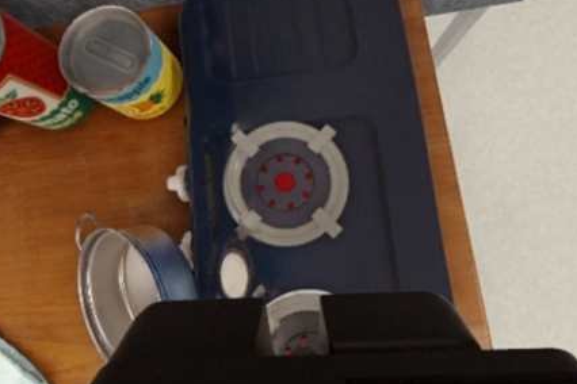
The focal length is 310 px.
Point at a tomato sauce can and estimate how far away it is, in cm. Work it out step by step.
Location: (37, 91)
Edge pixels: (19, 120), (49, 42)
Apparent size = sqrt((49 - 19)**2 + (120 - 42)**2) = 84 px
Physical size ~ 6.3 cm
Depth = focal length * physical size / apparent size = 310 * 6.3 / 84 = 23.2 cm
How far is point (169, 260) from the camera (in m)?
0.19
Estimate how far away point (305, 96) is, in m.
0.21
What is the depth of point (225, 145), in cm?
21.2
